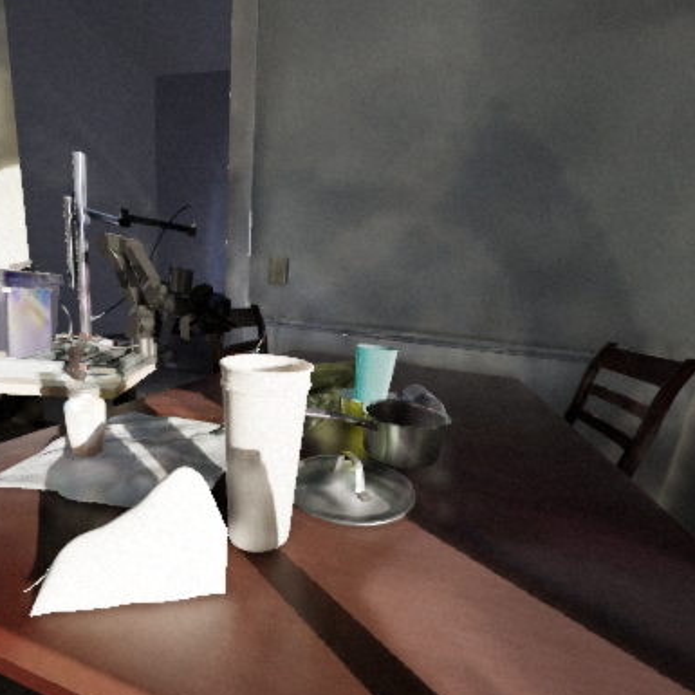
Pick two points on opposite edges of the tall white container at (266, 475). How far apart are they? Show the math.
Physical size ≈ 20.8 cm
Edges: (266, 355), (266, 550)
Size in pixels = 550 - 355 = 195 px
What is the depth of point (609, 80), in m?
1.259
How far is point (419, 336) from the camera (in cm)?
160.1
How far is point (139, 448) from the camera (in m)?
0.591
